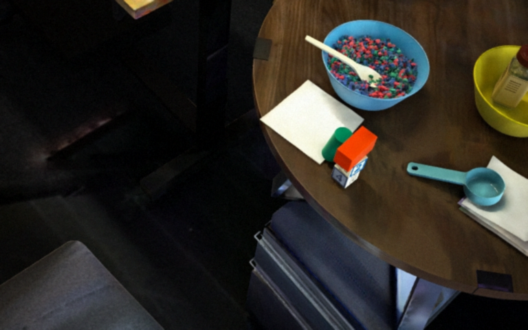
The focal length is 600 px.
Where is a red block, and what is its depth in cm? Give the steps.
Position in the image: (361, 141)
Opposite edges: (338, 164), (371, 132)
Span in the image = √((371 - 338)² + (164 - 132)²) = 46 px
Actual span ≈ 6.5 cm
Depth = focal length · actual span / span in the image = 600 · 6.5 / 46 = 84.8 cm
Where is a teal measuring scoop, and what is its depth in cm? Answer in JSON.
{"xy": [476, 185], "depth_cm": 91.4}
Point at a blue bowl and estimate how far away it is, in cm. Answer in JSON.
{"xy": [375, 31], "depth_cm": 101.6}
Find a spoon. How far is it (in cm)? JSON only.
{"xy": [364, 70], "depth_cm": 97.8}
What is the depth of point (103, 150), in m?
2.137
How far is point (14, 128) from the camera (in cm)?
214.9
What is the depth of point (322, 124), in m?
0.953
